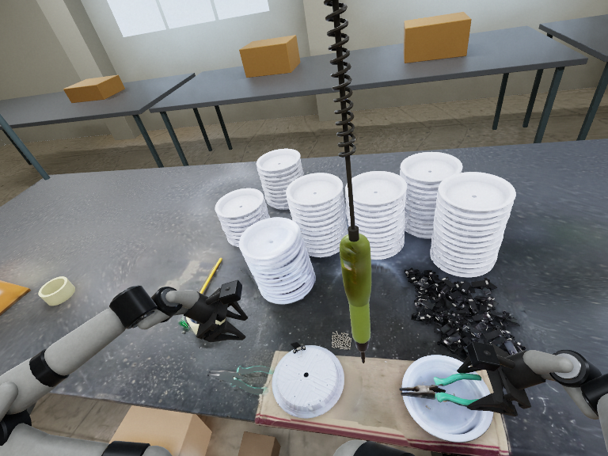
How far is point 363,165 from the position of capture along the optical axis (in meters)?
1.54

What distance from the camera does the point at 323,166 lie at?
5.232 ft

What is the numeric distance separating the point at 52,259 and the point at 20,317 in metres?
0.31

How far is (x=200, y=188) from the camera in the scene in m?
1.62

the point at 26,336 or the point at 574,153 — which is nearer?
the point at 26,336

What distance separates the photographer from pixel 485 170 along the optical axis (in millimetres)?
1345

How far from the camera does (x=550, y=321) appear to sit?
0.81 m

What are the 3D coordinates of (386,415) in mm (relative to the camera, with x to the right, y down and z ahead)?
(178, 404, 698)

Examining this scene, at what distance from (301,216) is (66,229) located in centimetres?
123.4

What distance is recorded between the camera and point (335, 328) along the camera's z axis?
88.8 centimetres

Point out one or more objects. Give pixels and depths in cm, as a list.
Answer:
- round white dish (385, 185): 99.4 cm
- green handled pliers (428, 393): 67.1 cm

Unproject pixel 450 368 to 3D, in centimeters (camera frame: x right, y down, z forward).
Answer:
(33.5, 32.2, 74.3)

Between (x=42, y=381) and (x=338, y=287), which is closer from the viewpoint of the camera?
(x=42, y=381)

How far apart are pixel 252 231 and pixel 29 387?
0.58 meters

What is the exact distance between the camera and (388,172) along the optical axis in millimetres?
1006

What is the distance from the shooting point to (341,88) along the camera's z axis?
317 mm

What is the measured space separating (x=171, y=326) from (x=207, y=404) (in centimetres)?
29.4

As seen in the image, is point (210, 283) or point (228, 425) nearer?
point (210, 283)
